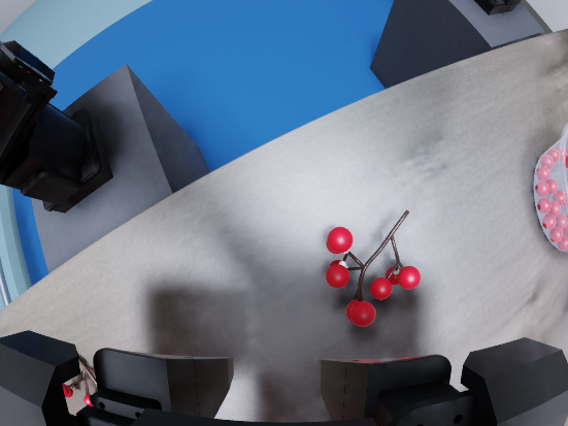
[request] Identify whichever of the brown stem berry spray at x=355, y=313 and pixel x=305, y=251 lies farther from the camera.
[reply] pixel x=305, y=251
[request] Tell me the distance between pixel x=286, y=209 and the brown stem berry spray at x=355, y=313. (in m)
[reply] about 0.077 meters
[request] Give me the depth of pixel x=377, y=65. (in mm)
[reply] about 420 millimeters
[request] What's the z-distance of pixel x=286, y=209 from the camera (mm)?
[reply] about 183 millimeters
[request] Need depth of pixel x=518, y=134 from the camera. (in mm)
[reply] about 185 millimeters
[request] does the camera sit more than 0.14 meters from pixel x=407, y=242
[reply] yes
